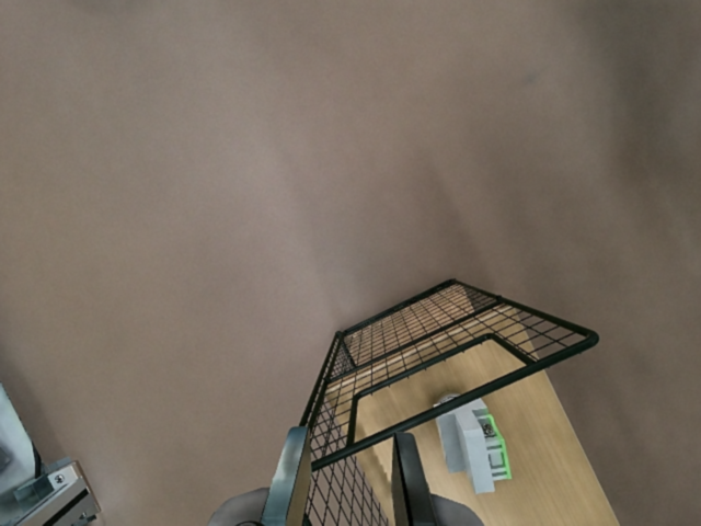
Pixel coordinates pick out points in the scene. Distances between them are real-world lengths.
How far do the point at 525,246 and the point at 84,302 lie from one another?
1.850ft

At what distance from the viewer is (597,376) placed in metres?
0.385

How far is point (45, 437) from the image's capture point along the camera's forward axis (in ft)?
1.405

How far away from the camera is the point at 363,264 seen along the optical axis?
0.393 m

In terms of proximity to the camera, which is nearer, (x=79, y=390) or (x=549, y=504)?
(x=549, y=504)

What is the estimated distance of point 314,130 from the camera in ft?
1.274

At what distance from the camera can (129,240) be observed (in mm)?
408

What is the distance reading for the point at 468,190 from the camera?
1.253 feet

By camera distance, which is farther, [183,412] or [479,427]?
[183,412]

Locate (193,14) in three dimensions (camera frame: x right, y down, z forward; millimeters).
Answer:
(-193, -305, 389)

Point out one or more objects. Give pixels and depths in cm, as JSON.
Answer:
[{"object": "black wire shelf", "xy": [483, 354], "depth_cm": 22.9}]

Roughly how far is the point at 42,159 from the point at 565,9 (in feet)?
2.187

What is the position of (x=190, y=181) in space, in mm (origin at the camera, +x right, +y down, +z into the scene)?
(-202, -103, 400)

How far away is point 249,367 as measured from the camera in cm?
40.8

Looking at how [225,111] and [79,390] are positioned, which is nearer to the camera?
[225,111]

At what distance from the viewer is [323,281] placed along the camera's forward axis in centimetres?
39.7

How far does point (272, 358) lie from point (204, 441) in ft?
0.473

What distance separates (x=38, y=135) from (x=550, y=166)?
2.099 feet
